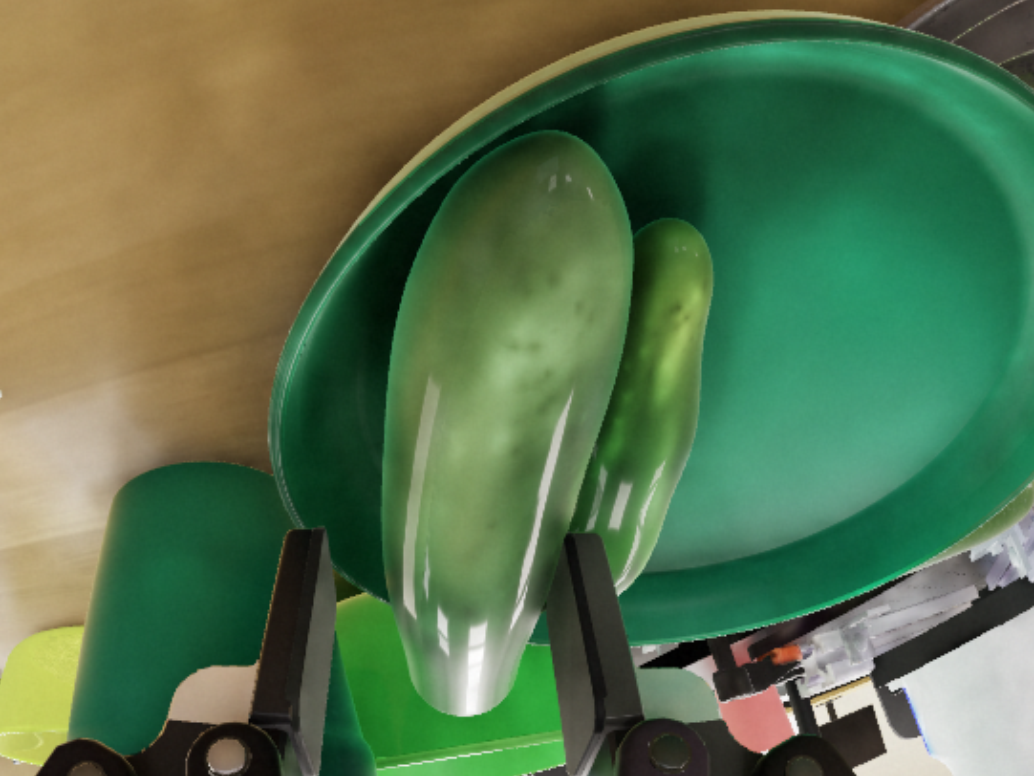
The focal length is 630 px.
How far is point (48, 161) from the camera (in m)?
0.073
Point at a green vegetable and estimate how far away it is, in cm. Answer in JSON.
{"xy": [528, 297], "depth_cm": 6.5}
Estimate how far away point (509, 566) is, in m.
0.095
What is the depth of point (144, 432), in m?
0.130
